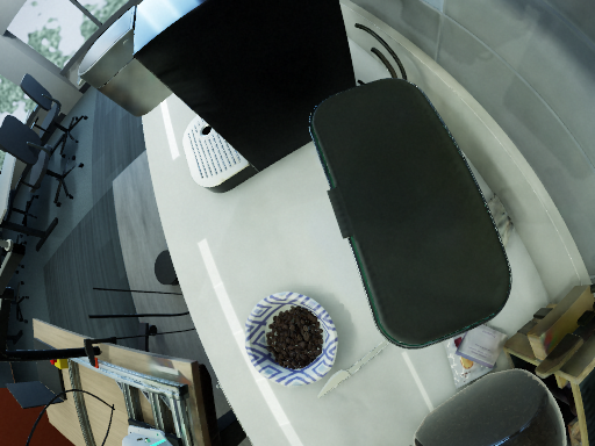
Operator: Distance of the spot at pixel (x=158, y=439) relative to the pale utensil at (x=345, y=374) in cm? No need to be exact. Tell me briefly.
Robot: Around 56 centimeters, point to point.
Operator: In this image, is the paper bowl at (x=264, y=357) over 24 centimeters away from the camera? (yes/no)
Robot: Yes.
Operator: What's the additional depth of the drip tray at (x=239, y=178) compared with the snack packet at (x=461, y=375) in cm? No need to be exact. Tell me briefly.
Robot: Close to 17 centimeters.
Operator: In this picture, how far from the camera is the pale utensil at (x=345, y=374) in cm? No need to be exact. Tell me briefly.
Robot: Around 37 centimeters.
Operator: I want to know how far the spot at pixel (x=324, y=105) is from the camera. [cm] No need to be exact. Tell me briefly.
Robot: Close to 24 centimeters.
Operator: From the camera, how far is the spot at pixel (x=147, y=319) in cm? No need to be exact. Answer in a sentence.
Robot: The depth is 153 centimeters.
